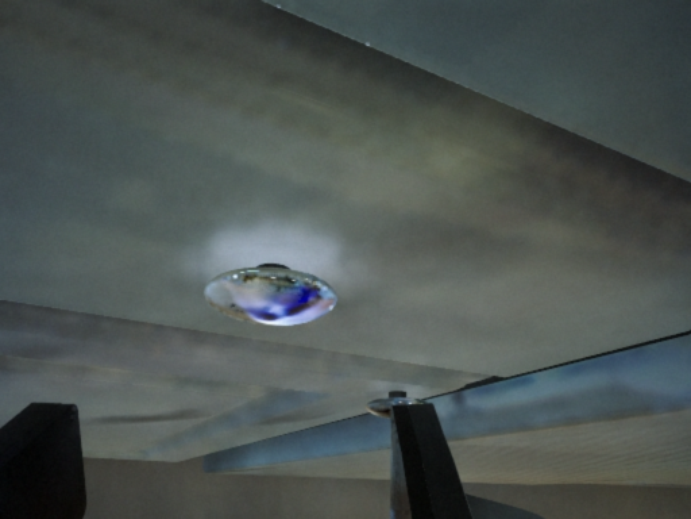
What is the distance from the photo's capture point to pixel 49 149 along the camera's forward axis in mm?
96

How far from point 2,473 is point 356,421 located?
0.367 meters

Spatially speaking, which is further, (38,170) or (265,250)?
(265,250)

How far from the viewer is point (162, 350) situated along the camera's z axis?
219 millimetres

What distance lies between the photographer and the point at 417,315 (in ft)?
0.571

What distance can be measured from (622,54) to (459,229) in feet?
0.200

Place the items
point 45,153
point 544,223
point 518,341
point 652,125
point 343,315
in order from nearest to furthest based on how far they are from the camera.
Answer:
point 652,125 < point 45,153 < point 544,223 < point 343,315 < point 518,341

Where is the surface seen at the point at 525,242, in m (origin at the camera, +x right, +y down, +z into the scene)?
(0.040, -0.004, 0.126)

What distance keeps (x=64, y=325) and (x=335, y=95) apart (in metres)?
0.157

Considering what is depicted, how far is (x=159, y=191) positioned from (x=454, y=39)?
0.222 ft

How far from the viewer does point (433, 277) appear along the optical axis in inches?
5.73

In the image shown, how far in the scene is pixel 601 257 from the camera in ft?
0.435

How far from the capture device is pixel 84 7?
7.3cm

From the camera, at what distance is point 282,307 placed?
132 millimetres

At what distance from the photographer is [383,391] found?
28.6 centimetres

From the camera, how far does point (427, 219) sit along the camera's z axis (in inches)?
4.59

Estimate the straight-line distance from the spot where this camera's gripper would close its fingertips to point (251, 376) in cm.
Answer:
15.8

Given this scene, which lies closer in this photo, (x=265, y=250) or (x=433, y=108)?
(x=433, y=108)

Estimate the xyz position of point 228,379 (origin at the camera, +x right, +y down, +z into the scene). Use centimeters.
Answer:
(-5.4, 5.5, 26.5)

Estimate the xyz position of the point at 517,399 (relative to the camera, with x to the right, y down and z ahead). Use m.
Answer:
(0.088, 0.071, 0.291)

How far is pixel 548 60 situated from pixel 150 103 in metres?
0.056

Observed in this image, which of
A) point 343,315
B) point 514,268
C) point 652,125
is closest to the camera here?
point 652,125

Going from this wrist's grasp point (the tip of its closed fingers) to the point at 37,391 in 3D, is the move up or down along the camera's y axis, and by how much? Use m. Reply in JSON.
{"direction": "down", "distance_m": 0.036}

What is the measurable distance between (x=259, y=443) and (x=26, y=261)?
489 mm

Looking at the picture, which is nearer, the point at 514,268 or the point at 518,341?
the point at 514,268

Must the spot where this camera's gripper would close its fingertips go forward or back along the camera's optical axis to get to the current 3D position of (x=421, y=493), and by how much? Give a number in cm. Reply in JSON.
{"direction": "back", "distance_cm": 3.3}

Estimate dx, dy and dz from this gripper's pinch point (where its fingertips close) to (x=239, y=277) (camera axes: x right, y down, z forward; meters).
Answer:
(-0.004, -0.029, 0.023)
